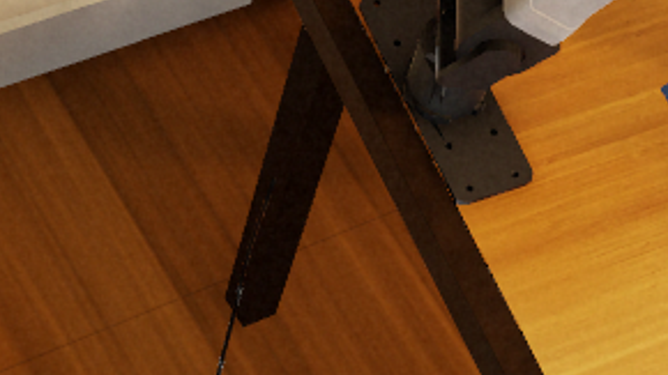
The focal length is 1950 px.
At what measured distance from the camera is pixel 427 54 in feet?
4.90

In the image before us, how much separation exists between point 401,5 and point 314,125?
8.34 inches

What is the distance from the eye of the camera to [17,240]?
2.06 m

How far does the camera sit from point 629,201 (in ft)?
5.03

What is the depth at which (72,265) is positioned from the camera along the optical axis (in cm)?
206.0

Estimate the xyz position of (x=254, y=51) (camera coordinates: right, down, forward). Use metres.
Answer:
(-0.091, -0.156, 2.261)

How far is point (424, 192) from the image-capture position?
1.51 metres

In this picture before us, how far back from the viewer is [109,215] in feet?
6.90

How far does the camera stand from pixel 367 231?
2.15 m

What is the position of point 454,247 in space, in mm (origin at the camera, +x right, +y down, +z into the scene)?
(92, 46, 1492)

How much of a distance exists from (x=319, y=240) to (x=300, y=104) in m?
0.41

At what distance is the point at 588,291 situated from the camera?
1.49 metres

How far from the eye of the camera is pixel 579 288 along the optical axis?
4.888 feet

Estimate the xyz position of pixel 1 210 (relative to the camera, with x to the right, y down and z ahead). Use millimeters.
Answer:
(-351, 25, 2081)

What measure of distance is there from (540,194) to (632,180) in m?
0.08
